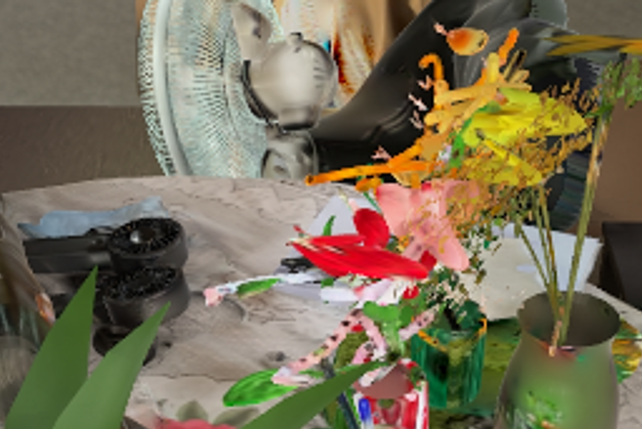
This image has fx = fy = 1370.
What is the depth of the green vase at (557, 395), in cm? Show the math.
Physical size ≈ 9.4 cm
Edge pixels: (499, 394), (619, 397)
Size in the image = √((619 - 499)² + (397 - 394)²) = 120 px
Distance from the camera = focal length × physical size / size in the image = 1370 × 9.4 / 120 = 107.3 cm
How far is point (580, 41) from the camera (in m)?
1.082
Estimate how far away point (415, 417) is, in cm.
106.0
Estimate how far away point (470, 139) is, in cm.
102.5
